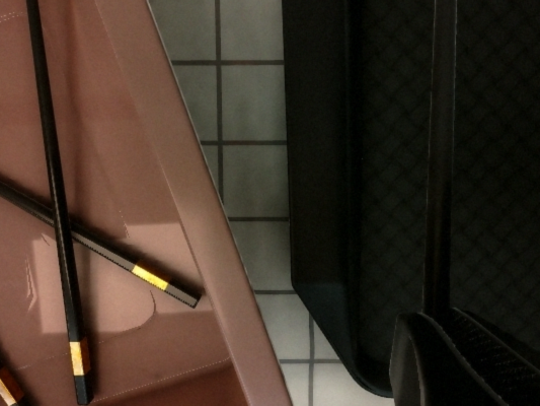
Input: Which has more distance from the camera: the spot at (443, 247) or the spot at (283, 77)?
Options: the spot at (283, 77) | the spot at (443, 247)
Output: the spot at (283, 77)
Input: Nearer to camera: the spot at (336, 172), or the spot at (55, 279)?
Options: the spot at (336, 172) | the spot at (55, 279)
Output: the spot at (336, 172)
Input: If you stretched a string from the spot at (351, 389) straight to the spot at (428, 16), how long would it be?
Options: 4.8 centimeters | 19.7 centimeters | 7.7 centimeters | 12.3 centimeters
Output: 19.7 centimeters
